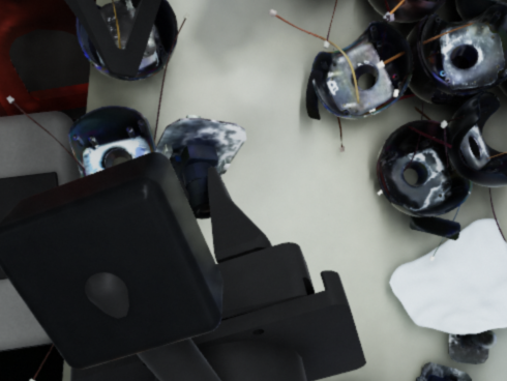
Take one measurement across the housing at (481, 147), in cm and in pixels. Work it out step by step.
Real size ≈ 7.8 cm
Endpoints: (464, 103), (496, 187)
Apparent size = √((496 - 464)² + (187 - 103)²) = 90 px
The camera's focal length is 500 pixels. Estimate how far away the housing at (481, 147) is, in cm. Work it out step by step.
Distance = focal length × real size / apparent size = 500 × 7.8 / 90 = 43.3 cm
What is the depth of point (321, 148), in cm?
47.7
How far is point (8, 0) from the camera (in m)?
0.793
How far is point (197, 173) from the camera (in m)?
0.246
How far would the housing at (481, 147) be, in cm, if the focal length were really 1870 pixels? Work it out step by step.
Distance = focal length × real size / apparent size = 1870 × 7.8 / 90 = 162.1 cm
